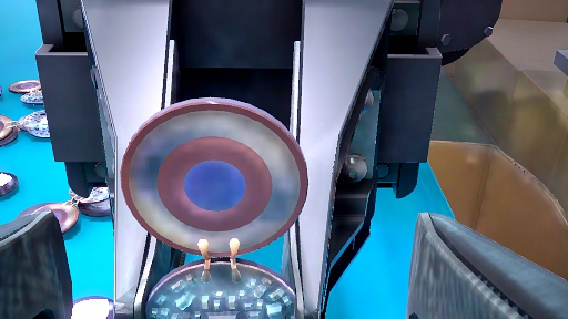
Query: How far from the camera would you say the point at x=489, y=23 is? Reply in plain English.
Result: The picture puts the point at x=489, y=23 at a depth of 10 in.
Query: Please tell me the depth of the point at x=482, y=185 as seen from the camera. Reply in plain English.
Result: The point at x=482, y=185 has a depth from the camera of 44 in.
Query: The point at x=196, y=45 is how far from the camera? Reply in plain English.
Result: The distance between the lens and the point at x=196, y=45 is 6 in.
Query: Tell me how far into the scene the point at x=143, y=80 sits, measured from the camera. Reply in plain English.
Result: As far as I can tell, the point at x=143, y=80 is 5 in from the camera.
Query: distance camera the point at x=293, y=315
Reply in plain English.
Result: Looking through the camera, the point at x=293, y=315 is about 4 in away.
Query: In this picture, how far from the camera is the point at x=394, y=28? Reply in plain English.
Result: The scene depth at the point at x=394, y=28 is 6 in.
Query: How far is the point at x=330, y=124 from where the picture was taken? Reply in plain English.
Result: From the lens, the point at x=330, y=124 is about 5 in away.
